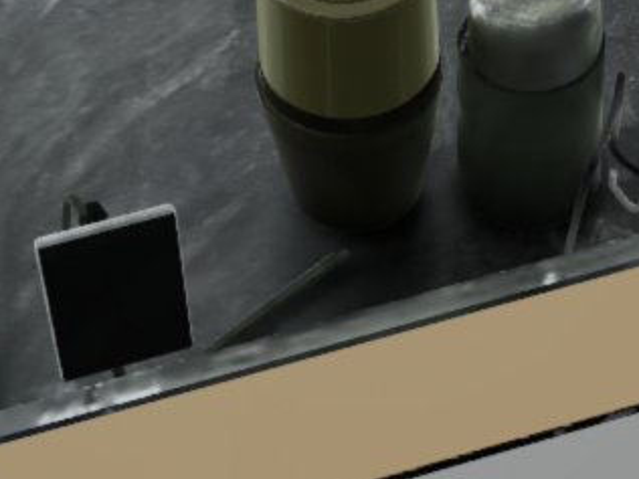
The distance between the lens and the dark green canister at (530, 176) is 1.6 m.
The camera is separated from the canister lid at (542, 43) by 1.5 m.
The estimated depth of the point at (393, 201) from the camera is 1.6 m.
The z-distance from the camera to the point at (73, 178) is 1.7 m.
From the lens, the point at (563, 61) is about 1.5 m away.
